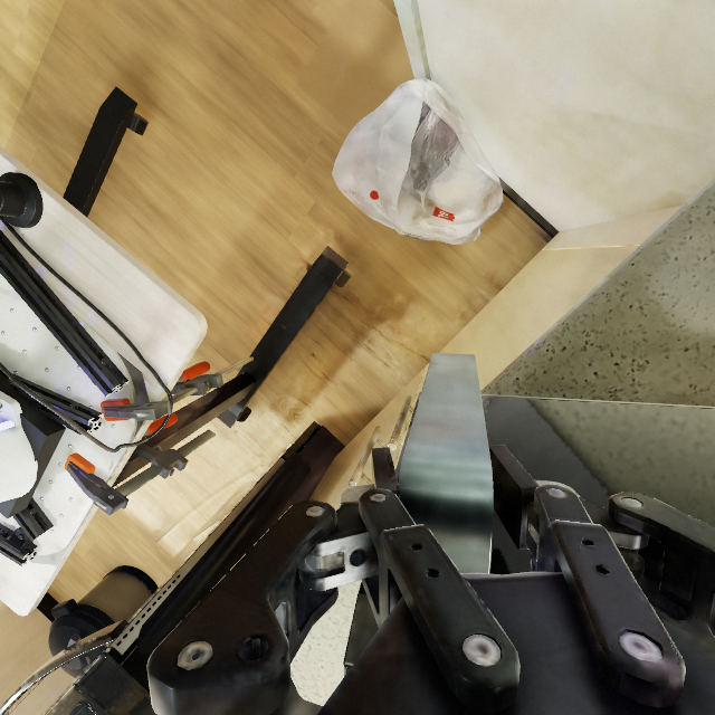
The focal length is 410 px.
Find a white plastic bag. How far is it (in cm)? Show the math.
Location: (400, 148)
Edges: (366, 115), (481, 230)
Apparent size = sqrt((481 - 366)**2 + (230 - 115)**2) = 163 px
Physical size ~ 37.2 cm
Depth = focal length * physical size / apparent size = 410 * 37.2 / 163 = 93.6 cm
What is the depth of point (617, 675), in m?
0.06
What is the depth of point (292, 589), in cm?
9.7
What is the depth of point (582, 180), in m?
0.60
